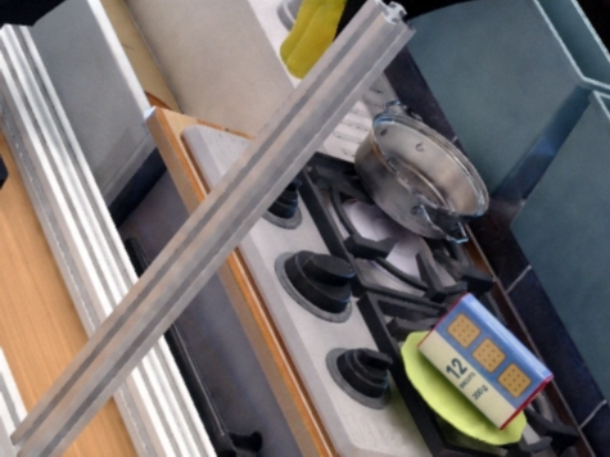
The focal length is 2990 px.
Input: Could a parallel gripper set to 0.03 m close around the stove knob at pixel (x=306, y=276)? Answer in JSON.
Output: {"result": false}
Input: What's the camera depth reading for the silver metal pot at pixel (x=437, y=199)? I need it in m. Answer in JSON.
Output: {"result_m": 2.05}
Input: Q: distance between the silver metal pot at pixel (x=437, y=199) and the stove knob at pixel (x=306, y=276)? I need it in m. Answer in JSON.
Output: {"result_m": 0.21}
